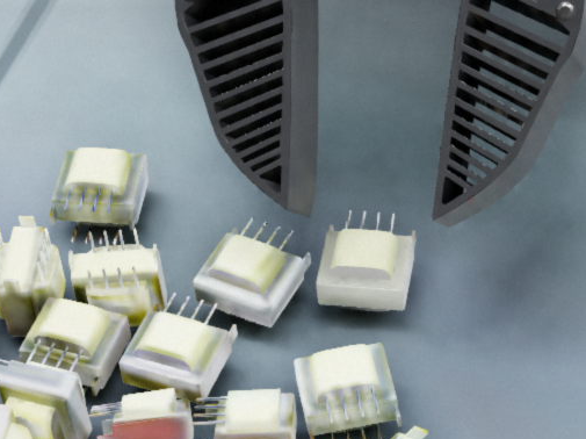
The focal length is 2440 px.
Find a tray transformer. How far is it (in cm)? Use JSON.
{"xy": [257, 419], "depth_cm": 45.6}
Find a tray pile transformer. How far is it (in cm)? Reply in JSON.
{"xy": [130, 430], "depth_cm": 45.8}
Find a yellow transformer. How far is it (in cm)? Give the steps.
Location: (361, 275)
Edge pixels: (322, 252), (411, 269)
Span in the image = sqrt((411 - 322)^2 + (269 - 252)^2) = 91 px
Physical span: about 1.8 cm
Distance from the camera = focal length * physical span / span in the image = 2440 * 1.8 / 91 = 48.3 cm
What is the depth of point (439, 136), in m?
0.524
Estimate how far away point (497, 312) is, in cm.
48.9
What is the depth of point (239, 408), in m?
0.459
